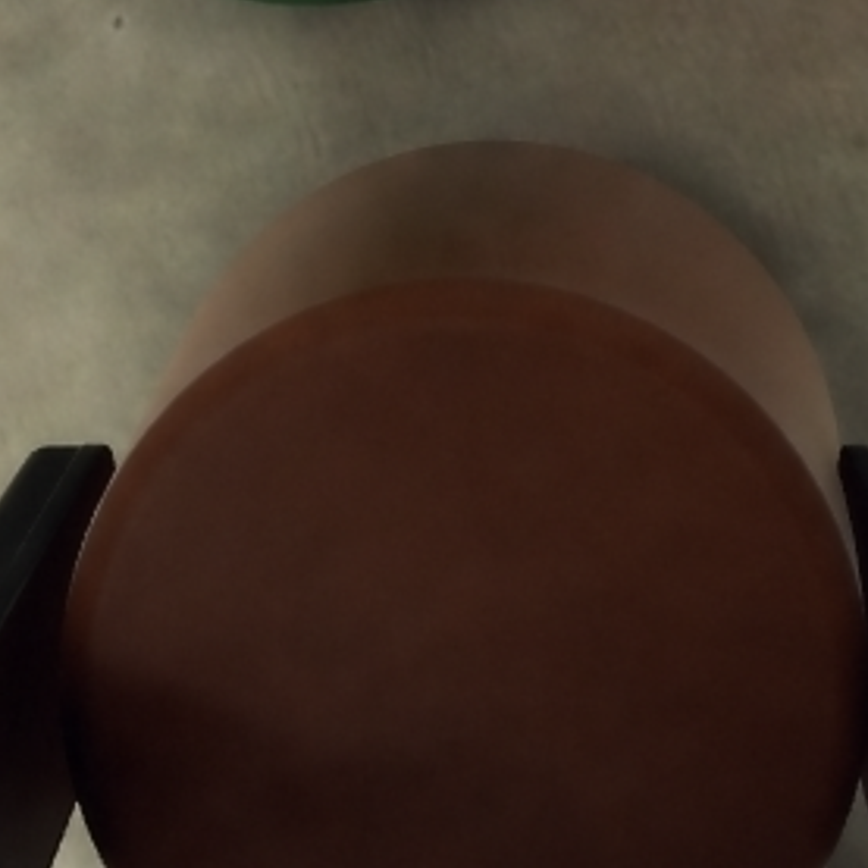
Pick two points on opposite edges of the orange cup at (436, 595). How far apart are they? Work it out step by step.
Real size: about 5.2 cm
Edge pixels: (128, 442), (852, 803)
Size in pixels = sqrt((852 - 128)^2 + (803 - 442)^2) = 809 px
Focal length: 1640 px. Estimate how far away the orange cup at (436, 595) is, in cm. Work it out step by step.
Distance from the camera = focal length * real size / size in pixels = 1640 * 5.2 / 809 = 10.5 cm
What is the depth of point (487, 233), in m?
0.124
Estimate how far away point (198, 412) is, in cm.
10.6
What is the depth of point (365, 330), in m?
0.106
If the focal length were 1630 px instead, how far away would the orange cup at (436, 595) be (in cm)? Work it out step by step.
Distance from the camera = focal length * real size / size in pixels = 1630 * 5.2 / 809 = 10.5 cm
